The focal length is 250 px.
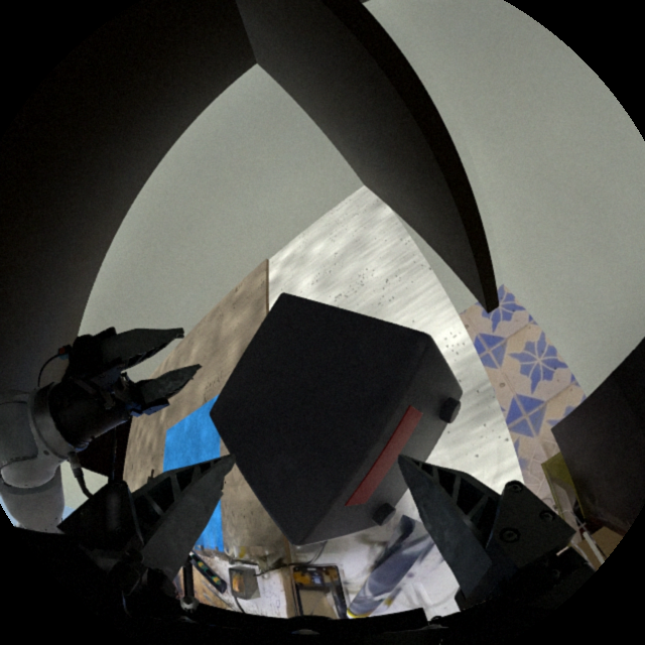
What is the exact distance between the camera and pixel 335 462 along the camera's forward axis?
0.464 feet

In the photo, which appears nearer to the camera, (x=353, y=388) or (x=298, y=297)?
(x=353, y=388)

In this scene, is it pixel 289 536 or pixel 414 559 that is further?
pixel 414 559

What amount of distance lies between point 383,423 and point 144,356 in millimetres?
190

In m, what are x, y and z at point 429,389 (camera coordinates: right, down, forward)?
(0.075, 0.047, 0.164)

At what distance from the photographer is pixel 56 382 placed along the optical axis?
156 mm

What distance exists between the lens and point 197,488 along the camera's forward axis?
0.07 metres

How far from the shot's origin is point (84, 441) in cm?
15.1

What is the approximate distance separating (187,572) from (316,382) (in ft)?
1.73

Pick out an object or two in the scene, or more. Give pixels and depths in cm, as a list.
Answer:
- large black box [297, 394]: 19.1 cm
- small grey square block [250, 588]: 20.6 cm

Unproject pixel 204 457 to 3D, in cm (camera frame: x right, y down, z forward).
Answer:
(-23.9, 27.1, 42.6)

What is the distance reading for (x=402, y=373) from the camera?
146mm

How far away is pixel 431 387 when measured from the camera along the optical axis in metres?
0.17

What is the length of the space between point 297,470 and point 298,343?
107 millimetres

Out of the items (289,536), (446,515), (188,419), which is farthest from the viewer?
(188,419)

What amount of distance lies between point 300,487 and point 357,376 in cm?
8.5

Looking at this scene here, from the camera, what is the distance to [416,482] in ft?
0.29

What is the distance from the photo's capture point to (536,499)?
44 millimetres
